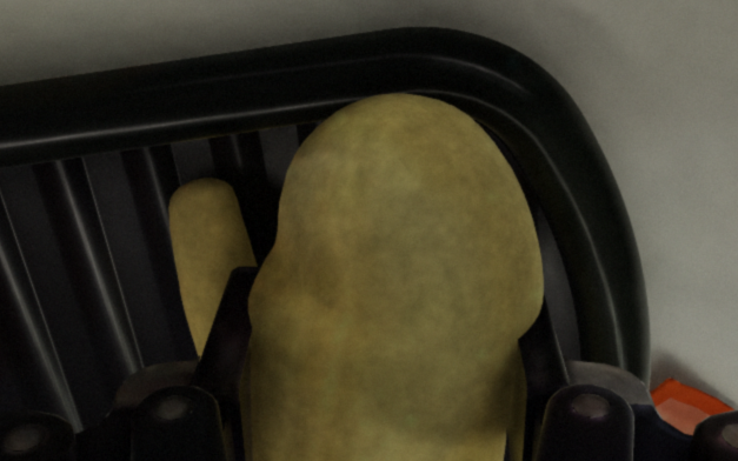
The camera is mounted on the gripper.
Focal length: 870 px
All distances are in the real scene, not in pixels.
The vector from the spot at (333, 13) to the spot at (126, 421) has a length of 3 in.
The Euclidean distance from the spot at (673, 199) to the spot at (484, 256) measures 3 in.
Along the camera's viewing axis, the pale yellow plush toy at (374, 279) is 5 in out.
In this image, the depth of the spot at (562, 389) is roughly 5 in.
